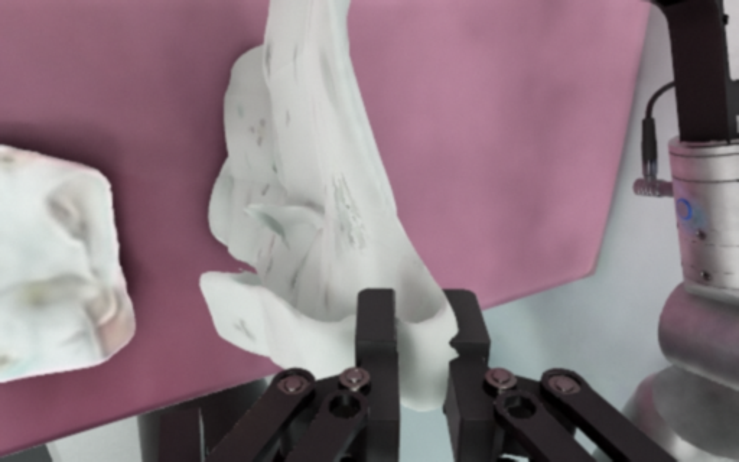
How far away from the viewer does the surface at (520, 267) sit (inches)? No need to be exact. 19 in
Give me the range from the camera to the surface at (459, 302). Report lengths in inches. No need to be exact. 4 in
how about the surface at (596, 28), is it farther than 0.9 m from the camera no
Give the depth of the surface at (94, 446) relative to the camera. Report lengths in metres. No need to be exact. 0.88 m
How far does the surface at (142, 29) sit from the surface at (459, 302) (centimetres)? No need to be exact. 25 cm
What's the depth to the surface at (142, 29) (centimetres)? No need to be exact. 28 cm
